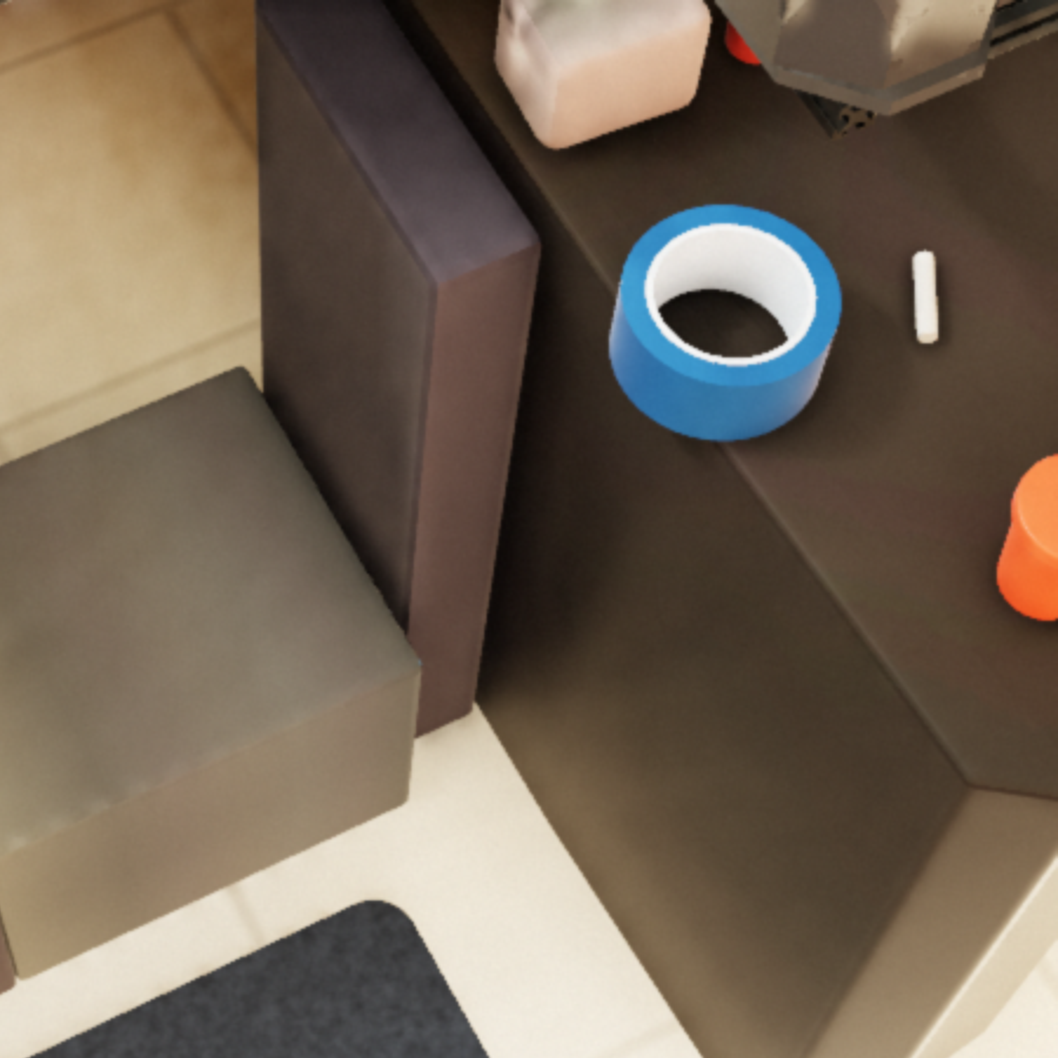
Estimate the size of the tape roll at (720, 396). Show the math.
Actual span: about 11.2 cm
Opposite edges: (702, 439), (748, 207)
Span in pixels = sqrt((748 - 702)^2 + (439 - 207)^2) = 237 px
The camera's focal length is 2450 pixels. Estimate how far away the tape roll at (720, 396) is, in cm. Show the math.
Depth = focal length * actual span / span in pixels = 2450 * 11.2 / 237 = 115.8 cm
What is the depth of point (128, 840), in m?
1.510
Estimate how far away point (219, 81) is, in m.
1.959
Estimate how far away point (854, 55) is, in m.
0.946
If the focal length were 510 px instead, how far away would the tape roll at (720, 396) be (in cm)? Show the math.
Depth = focal length * actual span / span in pixels = 510 * 11.2 / 237 = 24.1 cm
